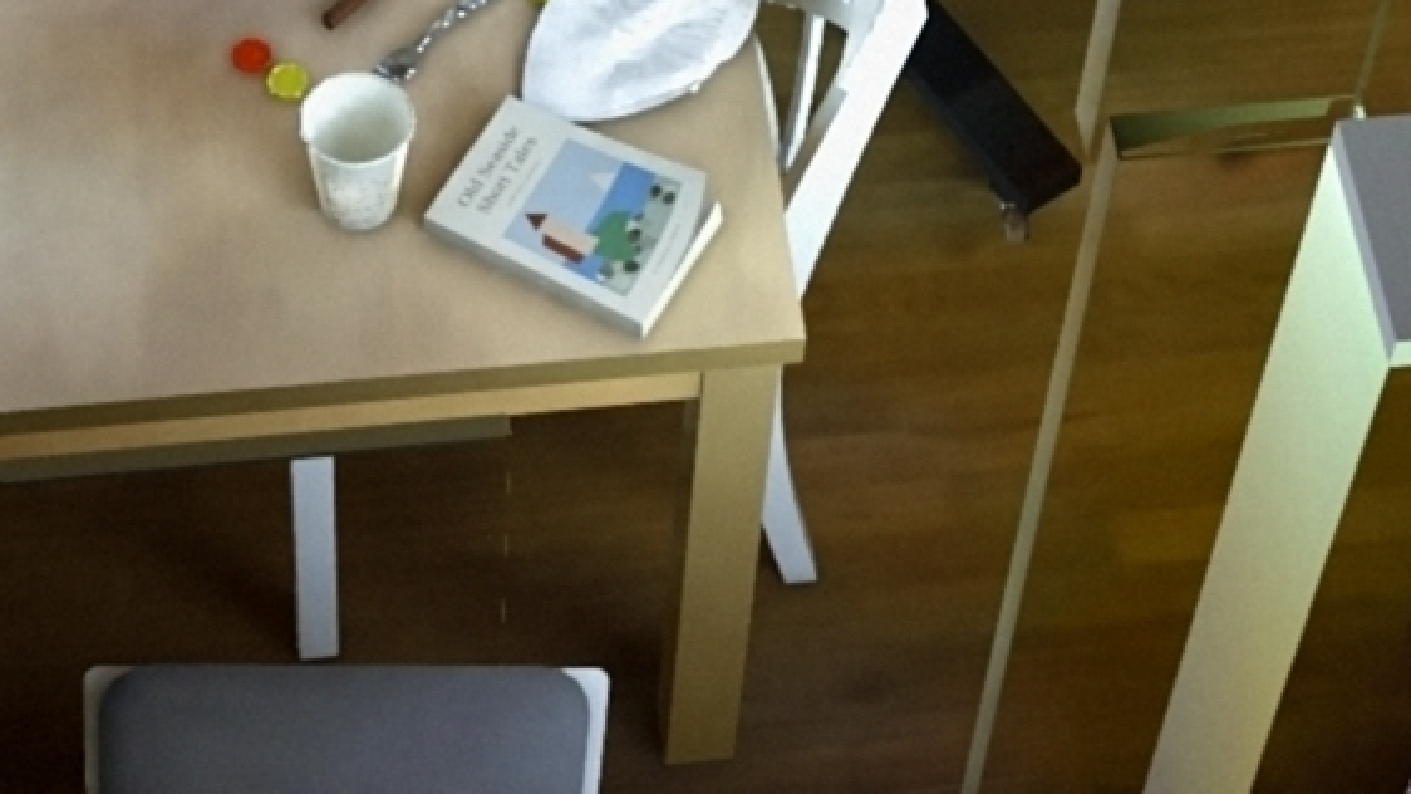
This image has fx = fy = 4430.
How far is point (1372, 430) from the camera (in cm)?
435.4
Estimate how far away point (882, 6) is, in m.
3.474
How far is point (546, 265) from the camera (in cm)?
347.3
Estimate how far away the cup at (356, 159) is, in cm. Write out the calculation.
True size ~ 12.8 cm
Opposite edges: (356, 73), (356, 228)
Apparent size = 228 - 73 = 155 px
Distance from the camera = focal length * true size / apparent size = 4430 * 12.8 / 155 = 365.8 cm
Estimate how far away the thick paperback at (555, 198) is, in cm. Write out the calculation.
True size ~ 20.2 cm
Opposite edges: (467, 155), (692, 265)
Apparent size = sqrt((692 - 467)**2 + (265 - 155)**2) = 250 px
Distance from the camera = focal length * true size / apparent size = 4430 * 20.2 / 250 = 357.9 cm
